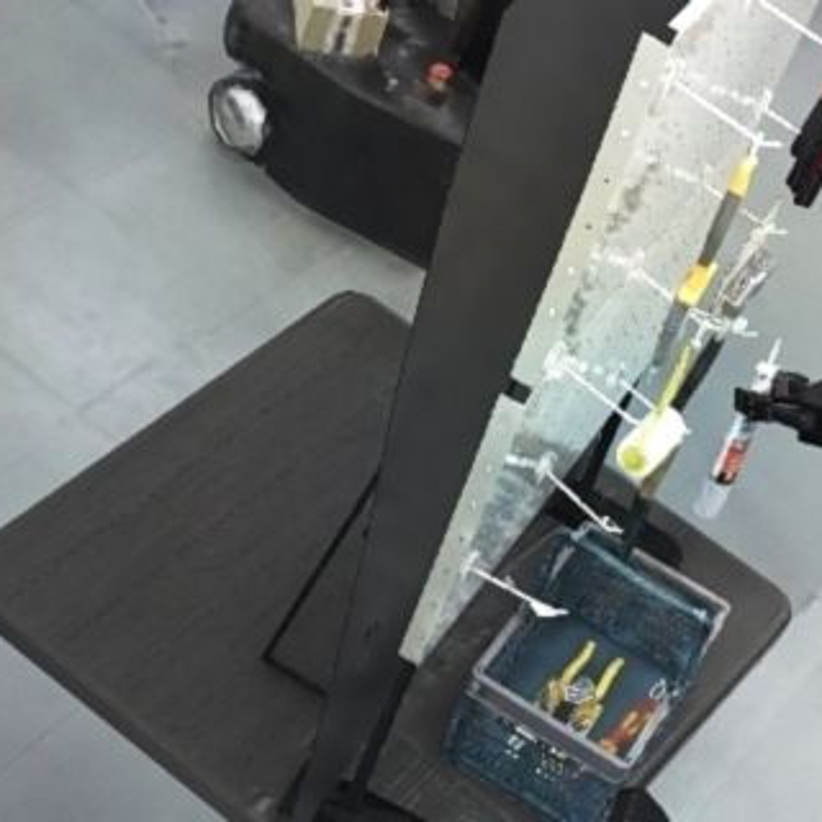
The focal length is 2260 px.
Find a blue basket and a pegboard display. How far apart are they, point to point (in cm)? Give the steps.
Blue basket: pixel (494, 676), depth ≈ 259.1 cm
Pegboard display: pixel (581, 209), depth ≈ 186.1 cm
Difference across the image ≈ 47.9 cm
Depth difference = 259.1 - 186.1 = 73.0 cm
Distance = √(difference across the image² + depth difference²) = √(47.9² + 73.0²) = 87.3 cm
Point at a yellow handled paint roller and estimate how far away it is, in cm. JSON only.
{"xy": [635, 463], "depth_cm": 223.0}
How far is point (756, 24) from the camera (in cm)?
202.9
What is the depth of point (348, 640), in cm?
213.8
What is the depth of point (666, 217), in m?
2.173
